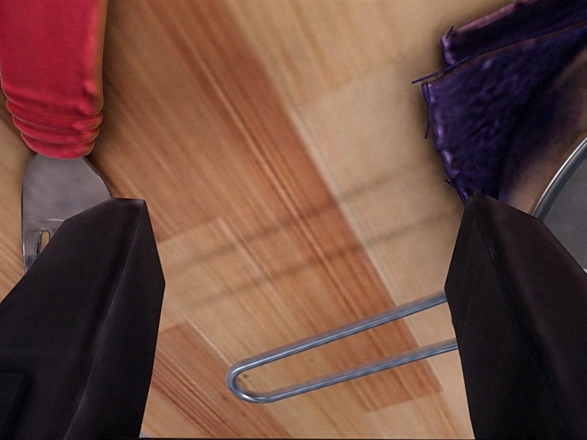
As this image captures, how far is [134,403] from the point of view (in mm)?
86

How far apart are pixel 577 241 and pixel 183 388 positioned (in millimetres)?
135

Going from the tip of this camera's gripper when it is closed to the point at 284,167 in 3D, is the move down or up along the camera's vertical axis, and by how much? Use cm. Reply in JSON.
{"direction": "up", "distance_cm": 1.8}

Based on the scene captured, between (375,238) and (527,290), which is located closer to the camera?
(527,290)

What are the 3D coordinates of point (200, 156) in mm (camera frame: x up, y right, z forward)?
(16, -23, 143)

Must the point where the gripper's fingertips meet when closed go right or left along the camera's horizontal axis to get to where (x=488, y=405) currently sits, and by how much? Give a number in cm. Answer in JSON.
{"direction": "right", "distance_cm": 2.6}

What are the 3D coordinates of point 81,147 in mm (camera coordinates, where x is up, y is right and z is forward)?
(16, -47, 128)

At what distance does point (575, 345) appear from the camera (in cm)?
6.9

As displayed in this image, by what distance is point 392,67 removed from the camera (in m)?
0.13

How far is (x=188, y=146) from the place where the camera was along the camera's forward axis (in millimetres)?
141

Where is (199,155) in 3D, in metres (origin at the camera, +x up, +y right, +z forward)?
(0.016, -0.023, 0.143)

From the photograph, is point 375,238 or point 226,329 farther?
point 226,329

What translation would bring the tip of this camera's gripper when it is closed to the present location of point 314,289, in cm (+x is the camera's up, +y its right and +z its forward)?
(-1.6, 0.5, 7.2)

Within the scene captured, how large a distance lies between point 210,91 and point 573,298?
0.09 meters

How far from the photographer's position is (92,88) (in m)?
0.12

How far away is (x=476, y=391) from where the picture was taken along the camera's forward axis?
8.8 centimetres

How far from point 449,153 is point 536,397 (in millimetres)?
74

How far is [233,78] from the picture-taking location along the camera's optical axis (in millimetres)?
130

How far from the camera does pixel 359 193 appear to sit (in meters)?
0.15

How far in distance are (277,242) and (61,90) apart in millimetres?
70

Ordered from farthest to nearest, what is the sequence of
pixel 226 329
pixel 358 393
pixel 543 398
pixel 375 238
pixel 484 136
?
pixel 358 393, pixel 226 329, pixel 375 238, pixel 484 136, pixel 543 398

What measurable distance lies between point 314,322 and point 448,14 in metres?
0.10

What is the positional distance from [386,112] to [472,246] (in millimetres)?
54

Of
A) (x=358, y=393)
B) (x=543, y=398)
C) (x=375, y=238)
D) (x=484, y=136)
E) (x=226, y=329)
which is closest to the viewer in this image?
(x=543, y=398)

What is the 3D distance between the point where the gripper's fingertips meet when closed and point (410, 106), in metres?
0.05

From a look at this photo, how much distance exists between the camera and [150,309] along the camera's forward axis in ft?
0.31

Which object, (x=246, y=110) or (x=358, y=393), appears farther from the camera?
(x=358, y=393)
